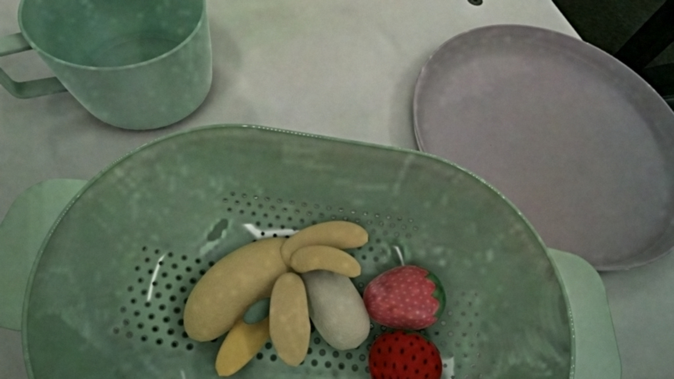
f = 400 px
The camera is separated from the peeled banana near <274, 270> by 253mm.
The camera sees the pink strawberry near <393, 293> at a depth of 253mm.
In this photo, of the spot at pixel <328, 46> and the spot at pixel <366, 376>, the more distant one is the spot at pixel <328, 46>.
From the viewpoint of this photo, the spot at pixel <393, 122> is 373mm away.
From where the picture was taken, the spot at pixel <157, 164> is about 236mm away.
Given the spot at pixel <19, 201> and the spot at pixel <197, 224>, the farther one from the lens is the spot at pixel <197, 224>.
